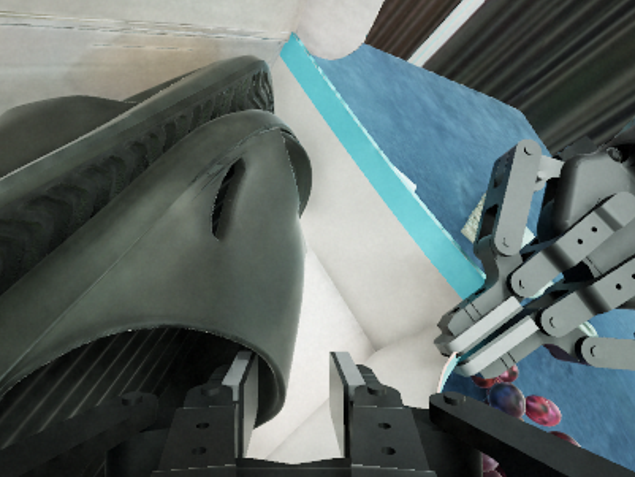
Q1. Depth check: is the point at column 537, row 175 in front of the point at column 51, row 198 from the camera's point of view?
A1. no

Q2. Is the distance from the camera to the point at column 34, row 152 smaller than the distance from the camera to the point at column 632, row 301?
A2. yes

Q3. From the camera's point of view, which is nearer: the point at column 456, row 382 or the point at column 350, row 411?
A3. point at column 350, row 411

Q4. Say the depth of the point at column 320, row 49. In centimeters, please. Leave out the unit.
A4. 24.1

